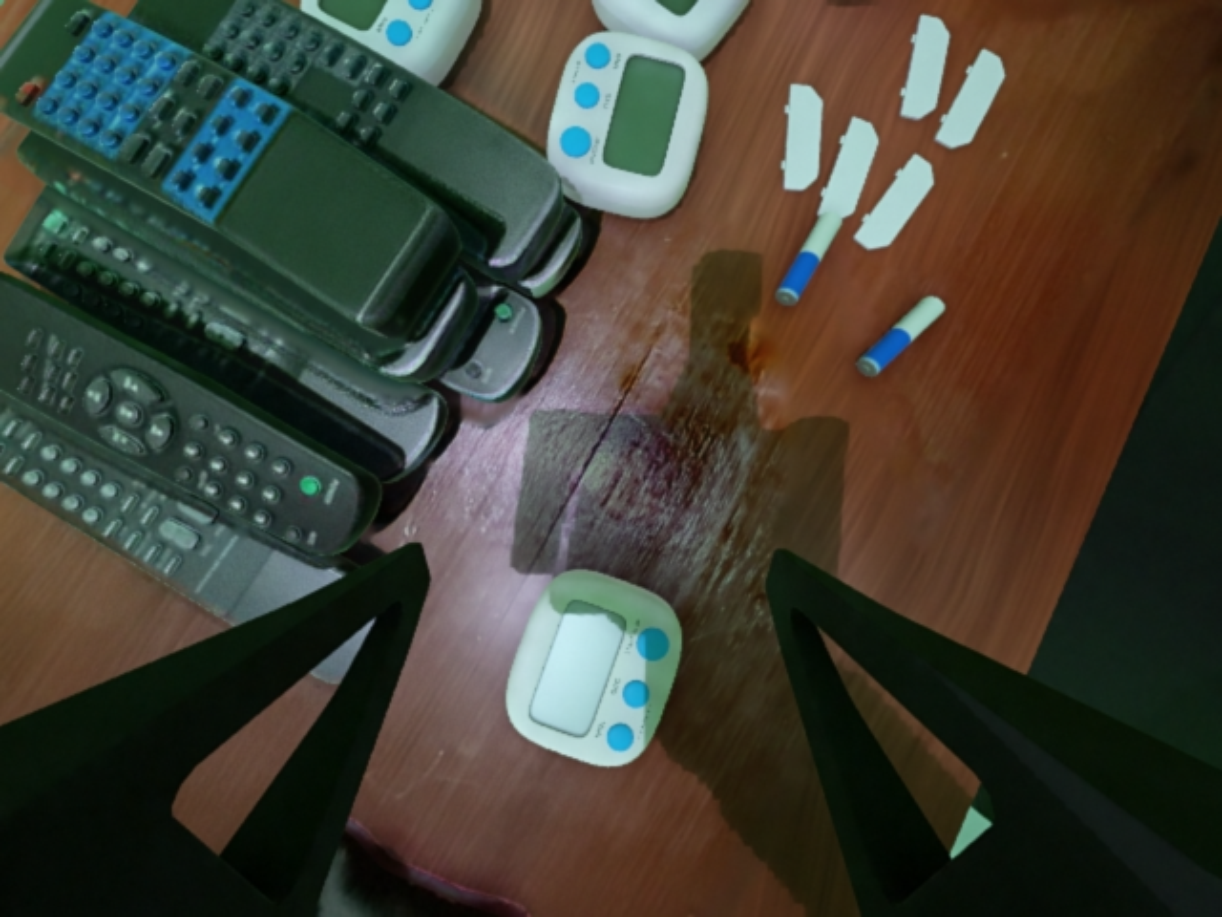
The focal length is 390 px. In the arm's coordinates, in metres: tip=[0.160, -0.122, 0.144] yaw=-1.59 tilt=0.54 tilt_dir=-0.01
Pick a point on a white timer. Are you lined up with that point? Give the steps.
White timer: at (611, 642)
Going straight down, the gripper lands at: (602, 525)
Gap right in the picture ≈ 0.005 m
Gap up in the picture ≈ -0.047 m
Picture right, in the arm's axes = (cos(yaw), sin(yaw)) = (cos(-1.59), sin(-1.59)) = (-0.019, -1.000)
Picture up, in the arm's axes = (-sin(yaw), cos(yaw)) = (1.000, -0.019)
Move = gap right · picture right + gap up · picture up = 0.005 · (-0.019, -1.000) + (-0.047) · (1.000, -0.019) = (-0.047, -0.004) m
Target = tip + move = (0.160, -0.122) + (-0.047, -0.004) = (0.113, -0.126) m
Distance to move = √((-0.047)² + (-0.004)²) = 0.047 m
Lined up (within 0.02 m)? 0.047 ≥ 0.02, so no
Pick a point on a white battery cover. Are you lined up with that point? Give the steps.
White battery cover: at (808, 134)
Going straight down, the gripper lands at: (602, 525)
Gap right in the picture ≈ 0.095 m
Gap up in the picture ≈ 0.190 m
Picture right, in the arm's axes = (cos(yaw), sin(yaw)) = (cos(-1.59), sin(-1.59)) = (-0.019, -1.000)
Picture up, in the arm's axes = (-sin(yaw), cos(yaw)) = (1.000, -0.019)
Move = gap right · picture right + gap up · picture up = 0.095 · (-0.019, -1.000) + 0.190 · (1.000, -0.019) = (0.188, -0.099) m
Target = tip + move = (0.160, -0.122) + (0.188, -0.099) = (0.348, -0.221) m
Distance to move = √(0.188² + (-0.099)²) = 0.212 m
Lined up (within 0.02 m)? 0.212 ≥ 0.02, so no
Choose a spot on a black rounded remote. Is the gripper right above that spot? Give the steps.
Black rounded remote: at (249, 451)
Going straight down, the gripper lands at: (602, 525)
Gap right in the picture ≈ -0.129 m
Gap up in the picture ≈ 0.029 m
Picture right, in the arm's axes = (cos(yaw), sin(yaw)) = (cos(-1.59), sin(-1.59)) = (-0.019, -1.000)
Picture up, in the arm's axes = (-sin(yaw), cos(yaw)) = (1.000, -0.019)
Move = gap right · picture right + gap up · picture up = -0.129 · (-0.019, -1.000) + 0.029 · (1.000, -0.019) = (0.031, 0.128) m
Target = tip + move = (0.160, -0.122) + (0.031, 0.128) = (0.191, 0.006) m
Distance to move = √(0.031² + 0.128²) = 0.132 m
Lined up (within 0.02 m)? 0.132 ≥ 0.02, so no
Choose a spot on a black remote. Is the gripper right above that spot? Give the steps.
Black remote: at (254, 172)
Going straight down, the gripper lands at: (602, 525)
Gap right in the picture ≈ -0.112 m
Gap up in the picture ≈ 0.117 m
Picture right, in the arm's axes = (cos(yaw), sin(yaw)) = (cos(-1.59), sin(-1.59)) = (-0.019, -1.000)
Picture up, in the arm's axes = (-sin(yaw), cos(yaw)) = (1.000, -0.019)
Move = gap right · picture right + gap up · picture up = -0.112 · (-0.019, -1.000) + 0.117 · (1.000, -0.019) = (0.119, 0.110) m
Target = tip + move = (0.160, -0.122) + (0.119, 0.110) = (0.279, -0.012) m
Distance to move = √(0.119² + 0.110²) = 0.162 m
Lined up (within 0.02 m)? 0.162 ≥ 0.02, so no
